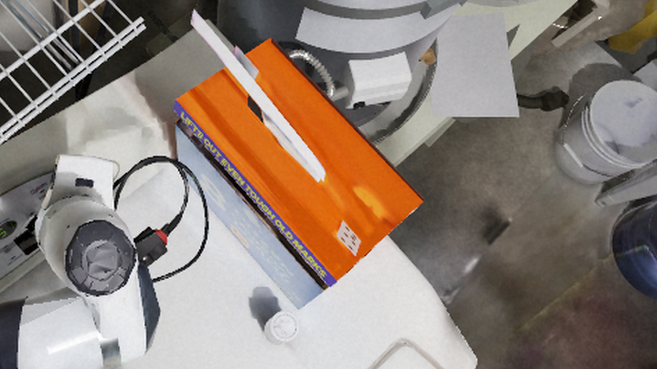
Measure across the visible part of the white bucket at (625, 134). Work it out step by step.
Real size ≈ 22.7 cm
Edges: (592, 96), (633, 169)
Apparent size = sqrt((633 - 592)^2 + (169 - 96)^2) = 84 px
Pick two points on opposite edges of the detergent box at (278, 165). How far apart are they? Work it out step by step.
Real size ≈ 28.4 cm
Edges: (201, 83), (364, 257)
Apparent size = sqrt((364 - 201)^2 + (257 - 83)^2) = 238 px
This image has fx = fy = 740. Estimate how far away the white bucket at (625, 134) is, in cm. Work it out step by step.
Depth = focal length * real size / apparent size = 740 * 22.7 / 84 = 200.0 cm
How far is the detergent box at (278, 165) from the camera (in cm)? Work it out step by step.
Depth = focal length * real size / apparent size = 740 * 28.4 / 238 = 88.3 cm
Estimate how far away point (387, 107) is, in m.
1.78
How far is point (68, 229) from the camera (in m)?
0.72
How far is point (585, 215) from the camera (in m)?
2.18
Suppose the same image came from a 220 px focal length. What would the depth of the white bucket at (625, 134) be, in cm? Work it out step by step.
Depth = focal length * real size / apparent size = 220 * 22.7 / 84 = 59.5 cm
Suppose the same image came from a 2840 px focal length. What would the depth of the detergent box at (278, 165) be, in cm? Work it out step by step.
Depth = focal length * real size / apparent size = 2840 * 28.4 / 238 = 338.9 cm
